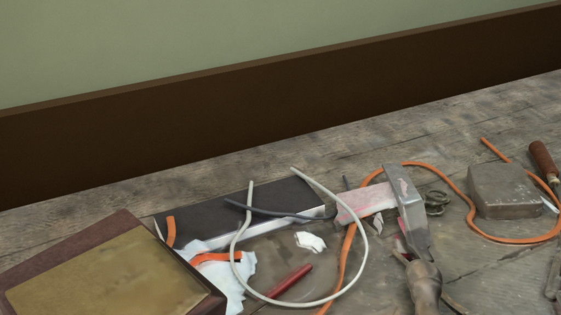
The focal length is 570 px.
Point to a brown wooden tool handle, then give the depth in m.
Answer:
(424, 284), 0.467 m

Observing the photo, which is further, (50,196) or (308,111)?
(308,111)

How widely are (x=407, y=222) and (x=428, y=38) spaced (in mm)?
332

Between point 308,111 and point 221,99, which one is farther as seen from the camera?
point 308,111

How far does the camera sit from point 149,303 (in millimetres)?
386

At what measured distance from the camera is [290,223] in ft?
1.901

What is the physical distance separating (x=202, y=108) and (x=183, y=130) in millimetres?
35

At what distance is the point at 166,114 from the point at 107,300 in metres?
0.302

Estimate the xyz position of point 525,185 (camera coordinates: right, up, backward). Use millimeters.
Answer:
(260, -30, -601)

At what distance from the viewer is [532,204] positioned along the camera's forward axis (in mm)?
577

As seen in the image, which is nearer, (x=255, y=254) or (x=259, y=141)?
(x=255, y=254)

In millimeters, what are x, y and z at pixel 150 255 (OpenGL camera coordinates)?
(-98, -74, -428)

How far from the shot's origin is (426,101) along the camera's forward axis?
82.1 cm

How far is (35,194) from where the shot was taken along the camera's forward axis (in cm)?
62.9

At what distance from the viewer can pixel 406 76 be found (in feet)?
2.565

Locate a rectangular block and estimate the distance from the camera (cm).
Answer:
(510,184), 60.5 cm

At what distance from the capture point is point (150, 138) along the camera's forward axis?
0.658m

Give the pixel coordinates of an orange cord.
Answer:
(533, 176)

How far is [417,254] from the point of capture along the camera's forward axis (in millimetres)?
501

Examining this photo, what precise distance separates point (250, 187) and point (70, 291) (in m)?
0.248

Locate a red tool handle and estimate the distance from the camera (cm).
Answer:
(273,295), 49.5 cm
